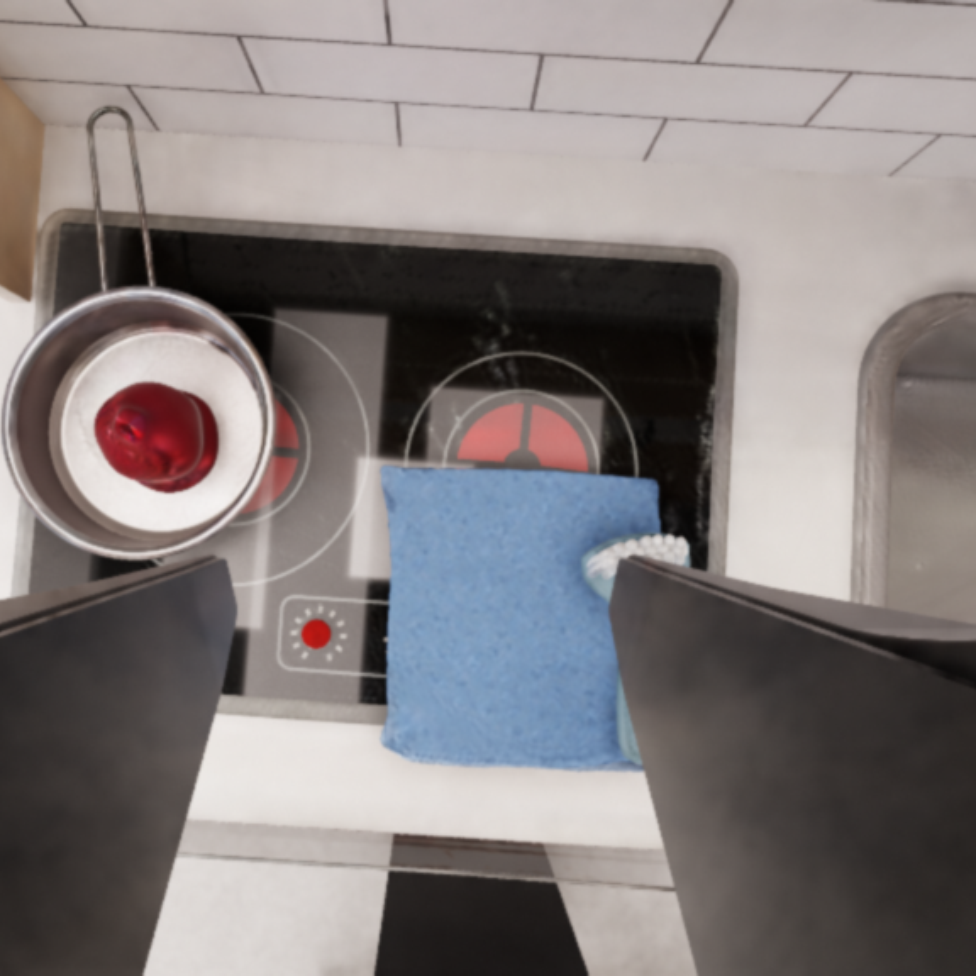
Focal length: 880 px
In image terms, is the blue cloth located at (493,544) left of the end effector? (Y/N) N.
Left or right of the claw is the silver metal pot located at (46,404)? Left.
How deep is the silver metal pot located at (46,404) relative to the fingertips, in the gripper's pointing direction in centimeters? 19.0 cm.
Tool tip moves 28 cm along its heading. Still short of the point at (614,60) afterwards? (Y/N) N.
how much distance between gripper fingers and the point at (246,658)
Measure in centimeters. 23.8 cm.
If I wanted my jaws lined up with the point at (614,60), how far would I slide sideways in centimeters? 6.1 cm right.
